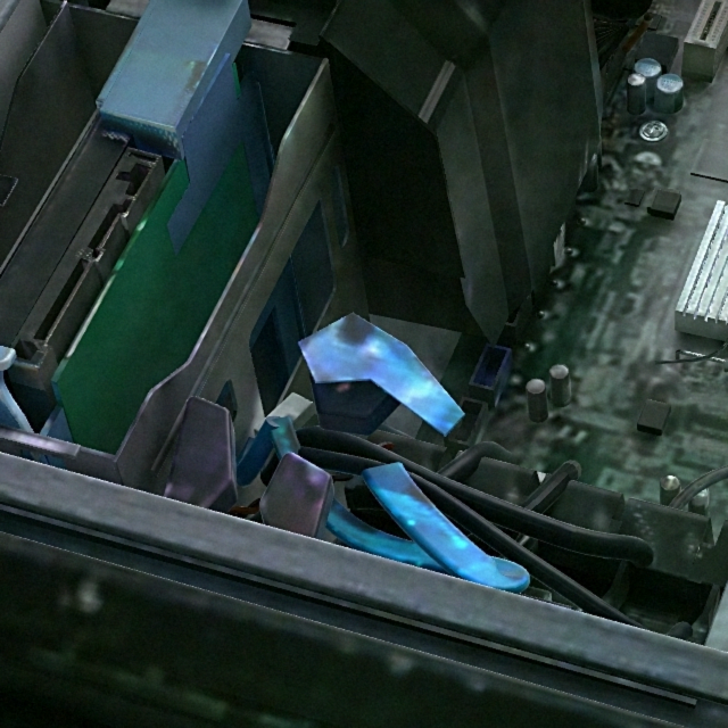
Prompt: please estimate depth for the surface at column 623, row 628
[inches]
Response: Around 19.1 inches.

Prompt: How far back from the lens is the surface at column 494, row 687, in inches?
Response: The depth is 18.9 inches.

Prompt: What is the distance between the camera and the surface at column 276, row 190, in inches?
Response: That's 23.0 inches.

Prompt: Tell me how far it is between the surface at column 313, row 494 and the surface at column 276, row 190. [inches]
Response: About 3.2 inches, straight-line.

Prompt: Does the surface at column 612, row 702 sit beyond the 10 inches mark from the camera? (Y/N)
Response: Y

